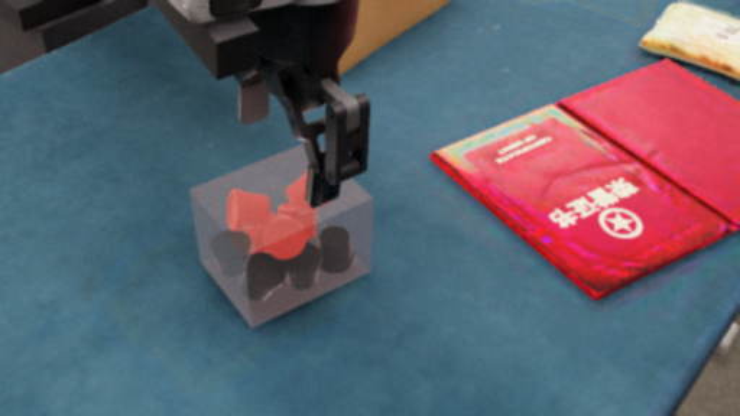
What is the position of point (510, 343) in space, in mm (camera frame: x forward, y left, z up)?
(664, -104, -100)

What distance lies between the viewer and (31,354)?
64.4 cm

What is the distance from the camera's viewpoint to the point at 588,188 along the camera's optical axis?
79.3cm

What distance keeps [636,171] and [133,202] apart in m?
0.447

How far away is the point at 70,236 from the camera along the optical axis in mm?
738

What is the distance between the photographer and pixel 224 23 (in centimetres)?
47.2

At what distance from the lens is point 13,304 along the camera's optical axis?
0.680m

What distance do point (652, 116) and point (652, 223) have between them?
0.532 ft

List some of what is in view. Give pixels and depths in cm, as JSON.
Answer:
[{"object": "clear box", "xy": [252, 249], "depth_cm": 62.2}, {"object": "pale yellow bag", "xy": [694, 25], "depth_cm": 96.6}, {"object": "red certificate folder", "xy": [661, 146], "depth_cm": 84.2}]

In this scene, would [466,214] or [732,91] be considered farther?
[732,91]

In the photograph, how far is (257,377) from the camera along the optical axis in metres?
0.634

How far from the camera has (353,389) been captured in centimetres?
62.8

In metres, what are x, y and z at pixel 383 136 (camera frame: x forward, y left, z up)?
(0.854, -0.013, 0.068)

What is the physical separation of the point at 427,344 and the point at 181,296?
0.192 meters

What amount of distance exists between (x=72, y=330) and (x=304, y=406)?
0.186m

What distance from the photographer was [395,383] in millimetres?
633

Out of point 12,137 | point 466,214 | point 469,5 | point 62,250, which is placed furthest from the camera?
point 469,5
